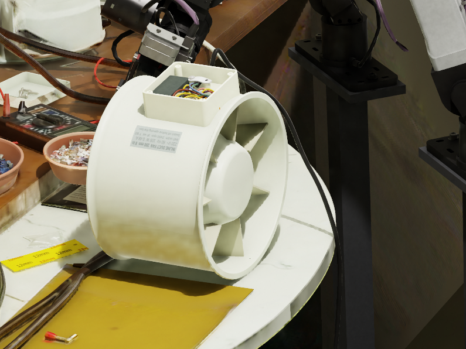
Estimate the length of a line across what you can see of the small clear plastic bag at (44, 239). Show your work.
Physical size: about 3.9 cm
Opposite edges: (30, 242), (63, 237)
Size in the image = sqrt((63 - 30)^2 + (242 - 237)^2) = 33 px
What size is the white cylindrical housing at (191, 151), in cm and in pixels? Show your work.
Physical size: about 22.4 cm
Opposite edges: (171, 264), (207, 65)
Size in the image = sqrt((207 - 171)^2 + (264 - 65)^2) = 202 px
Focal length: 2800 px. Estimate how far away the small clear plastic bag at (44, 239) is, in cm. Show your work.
Depth = focal length * physical size / size in the image = 2800 * 3.9 / 33 = 330.9 cm
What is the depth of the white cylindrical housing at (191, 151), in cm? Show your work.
Depth = focal length * physical size / size in the image = 2800 * 22.4 / 202 = 310.5 cm
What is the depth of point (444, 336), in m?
4.75
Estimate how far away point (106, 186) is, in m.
3.06
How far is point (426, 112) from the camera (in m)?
4.67
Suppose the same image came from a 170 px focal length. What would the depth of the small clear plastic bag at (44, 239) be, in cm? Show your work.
Depth = focal length * physical size / size in the image = 170 * 3.9 / 33 = 20.1 cm
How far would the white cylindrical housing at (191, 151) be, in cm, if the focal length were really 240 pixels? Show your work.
Depth = focal length * physical size / size in the image = 240 * 22.4 / 202 = 26.6 cm
